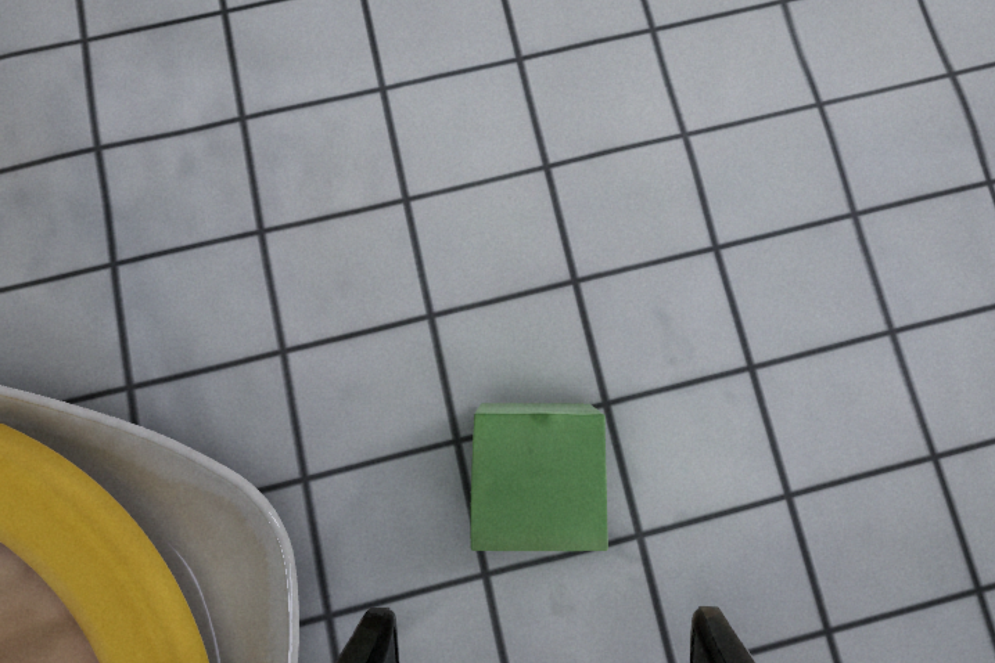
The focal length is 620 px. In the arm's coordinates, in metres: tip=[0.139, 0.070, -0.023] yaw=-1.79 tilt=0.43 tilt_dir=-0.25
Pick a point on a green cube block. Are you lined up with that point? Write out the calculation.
Green cube block: pixel (552, 460)
Spot straight below the gripper: (532, 541)
Gap right in the image ≈ 0.005 m
Gap up in the image ≈ 0.030 m
Image right, in the arm's axes = (cos(yaw), sin(yaw)) = (cos(-1.79), sin(-1.79)) = (-0.217, -0.976)
Image up, in the arm's axes = (-sin(yaw), cos(yaw)) = (0.976, -0.217)
Move = gap right * image right + gap up * image up = 0.005 * (-0.217, -0.976) + 0.030 * (0.976, -0.217) = (0.028, -0.011) m
Goal = tip + move = (0.139, 0.070) + (0.028, -0.011) = (0.167, 0.059) m
Length of the move = sqrt(0.028^2 + (-0.011)^2) = 0.030 m
Lined up (within 0.02 m)? 0.030 >= 0.02, so no
